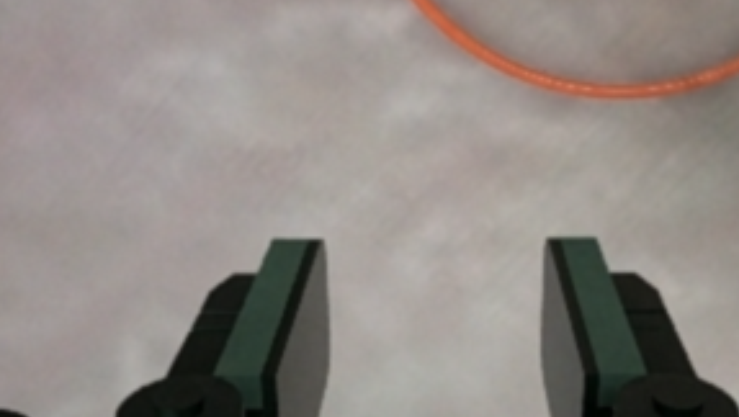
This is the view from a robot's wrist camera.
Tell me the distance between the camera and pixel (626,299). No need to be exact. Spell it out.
Thirteen centimetres.

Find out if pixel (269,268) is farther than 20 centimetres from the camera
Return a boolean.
False

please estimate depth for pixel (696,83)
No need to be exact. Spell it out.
Twenty-six centimetres.

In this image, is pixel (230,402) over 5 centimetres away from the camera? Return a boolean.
True

